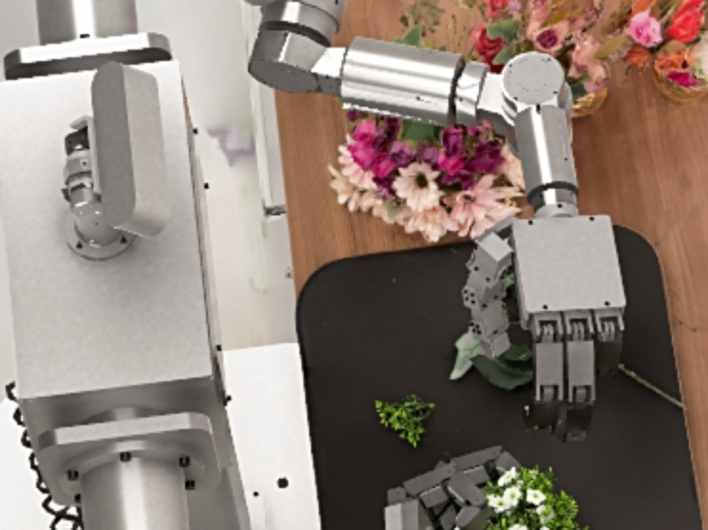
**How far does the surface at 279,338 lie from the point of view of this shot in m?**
5.47

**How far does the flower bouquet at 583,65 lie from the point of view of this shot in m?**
4.59

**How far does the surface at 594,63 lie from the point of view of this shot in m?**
4.59

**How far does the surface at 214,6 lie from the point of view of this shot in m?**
5.66

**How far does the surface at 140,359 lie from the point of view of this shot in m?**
4.03

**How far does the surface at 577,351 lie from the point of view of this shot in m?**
4.24

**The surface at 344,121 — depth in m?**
4.76

